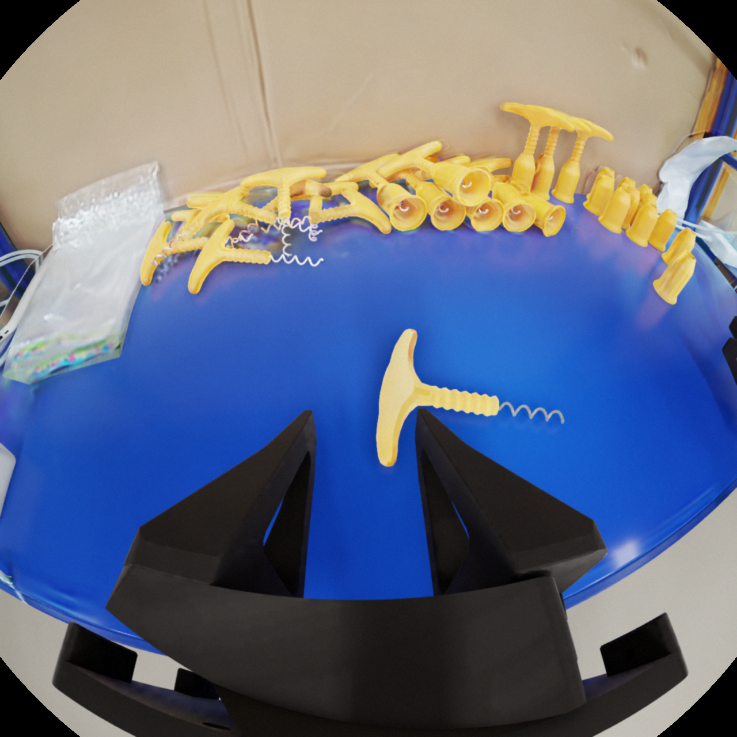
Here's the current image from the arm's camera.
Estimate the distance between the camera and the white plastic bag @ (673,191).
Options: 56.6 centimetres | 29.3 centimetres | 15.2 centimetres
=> 29.3 centimetres
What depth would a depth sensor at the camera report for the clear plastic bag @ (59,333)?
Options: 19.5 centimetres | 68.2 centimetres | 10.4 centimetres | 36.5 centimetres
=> 19.5 centimetres
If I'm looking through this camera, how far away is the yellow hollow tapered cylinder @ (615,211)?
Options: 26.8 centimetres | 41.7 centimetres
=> 26.8 centimetres
